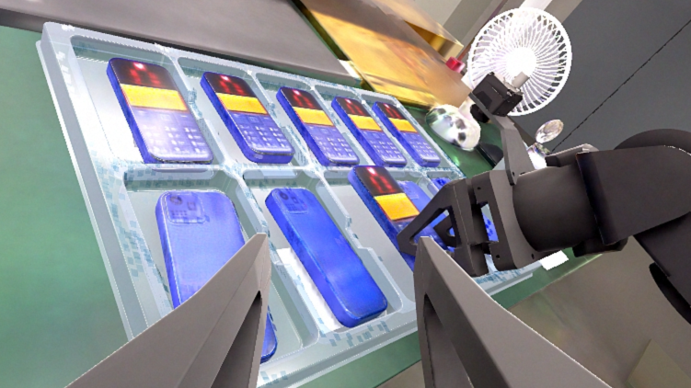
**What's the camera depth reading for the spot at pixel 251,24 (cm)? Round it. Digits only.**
59

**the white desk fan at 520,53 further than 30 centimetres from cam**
Yep.

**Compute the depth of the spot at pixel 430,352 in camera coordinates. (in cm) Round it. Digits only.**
10

